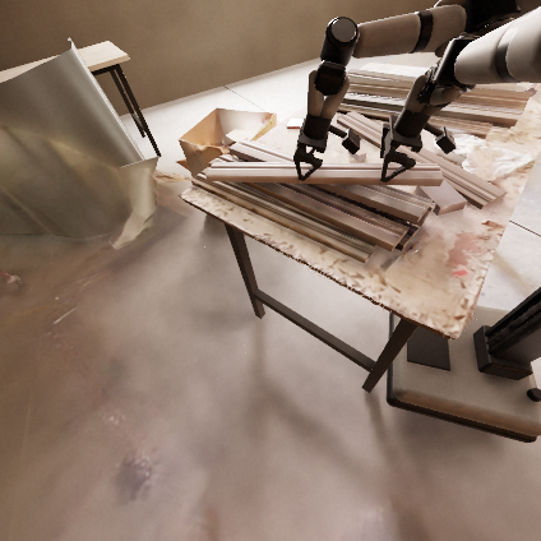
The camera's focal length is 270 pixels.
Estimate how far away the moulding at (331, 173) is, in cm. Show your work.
True size: about 58.8 cm
Edges: (206, 172), (442, 175)
Size in pixels = sqrt((442 - 206)^2 + (175 - 172)^2) = 236 px
Depth = focal length * true size / size in pixels = 270 * 58.8 / 236 = 67.3 cm
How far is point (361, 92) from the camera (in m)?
1.03
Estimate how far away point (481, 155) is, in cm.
75.5
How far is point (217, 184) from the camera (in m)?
0.81
